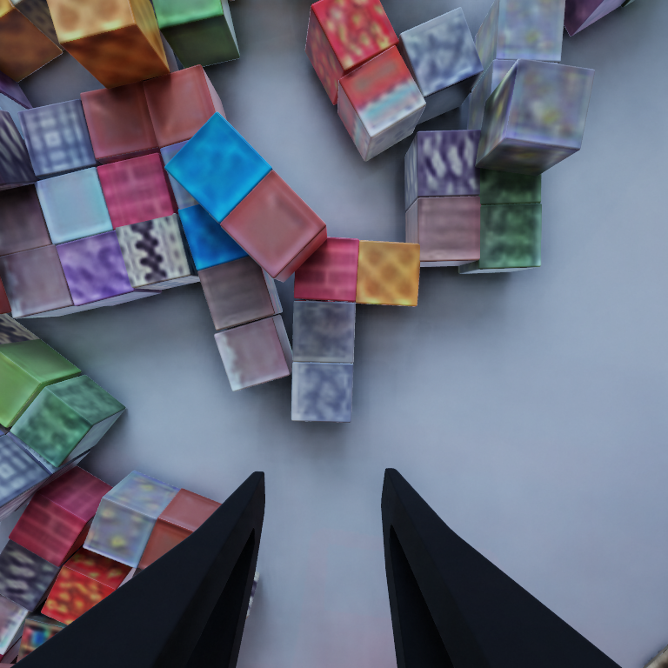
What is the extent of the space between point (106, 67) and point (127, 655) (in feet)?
0.438

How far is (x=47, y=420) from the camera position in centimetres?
12.1

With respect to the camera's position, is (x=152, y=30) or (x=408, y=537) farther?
(x=152, y=30)

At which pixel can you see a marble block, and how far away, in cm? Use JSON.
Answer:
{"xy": [446, 55], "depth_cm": 11.1}

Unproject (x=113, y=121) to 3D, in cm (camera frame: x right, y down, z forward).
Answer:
(-6.8, -6.5, 11.2)

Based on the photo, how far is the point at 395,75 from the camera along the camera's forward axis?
0.111 meters

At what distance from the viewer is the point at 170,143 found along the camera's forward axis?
0.113 m

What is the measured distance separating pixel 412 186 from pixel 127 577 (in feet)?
0.571

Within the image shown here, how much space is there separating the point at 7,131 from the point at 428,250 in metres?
0.129

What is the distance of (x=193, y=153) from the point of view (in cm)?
9.4

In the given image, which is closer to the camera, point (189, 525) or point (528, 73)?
point (528, 73)

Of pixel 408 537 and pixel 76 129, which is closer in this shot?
pixel 408 537

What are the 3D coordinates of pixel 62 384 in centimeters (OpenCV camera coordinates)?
(-9.4, 1.7, 12.6)

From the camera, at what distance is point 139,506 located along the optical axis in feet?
0.414

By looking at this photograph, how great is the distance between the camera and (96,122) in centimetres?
11.2

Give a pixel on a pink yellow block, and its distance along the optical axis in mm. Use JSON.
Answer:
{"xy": [388, 276], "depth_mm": 117}

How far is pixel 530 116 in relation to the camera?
9.3 cm

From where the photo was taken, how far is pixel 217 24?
0.112 m

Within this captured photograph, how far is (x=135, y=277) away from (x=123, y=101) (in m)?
0.053
